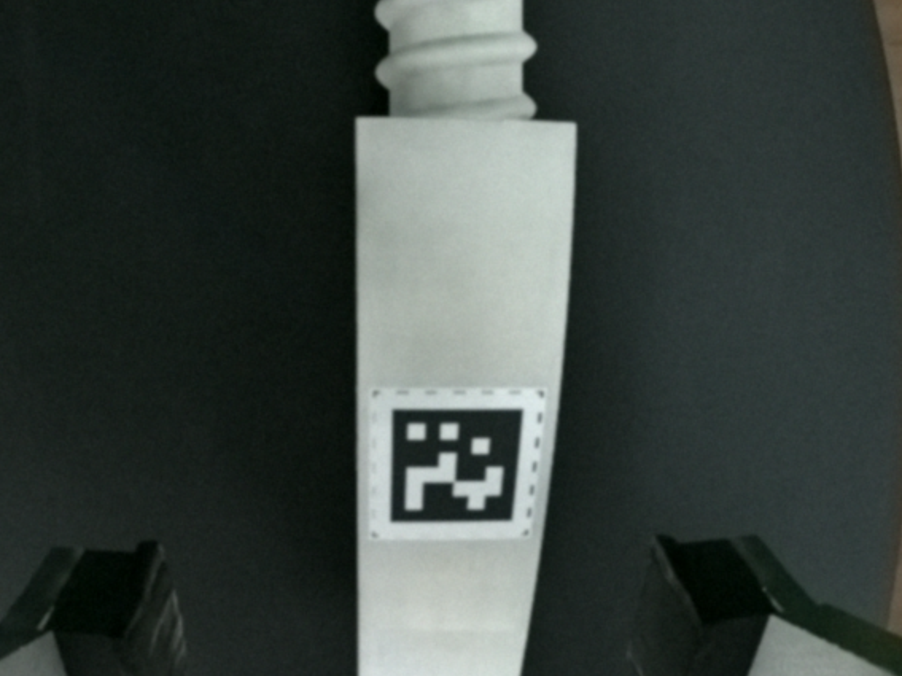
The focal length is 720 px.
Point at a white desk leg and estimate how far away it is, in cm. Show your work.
Position in the image: (449, 554)
Endpoints: (358, 317), (565, 317)
Span in the image = 565 − 358 = 207 px
True span ≈ 3.0 cm
Distance = focal length × true span / span in the image = 720 × 3.0 / 207 = 10.4 cm
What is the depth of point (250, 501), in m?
0.145
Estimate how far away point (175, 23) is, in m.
0.115
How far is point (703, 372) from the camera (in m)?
0.132
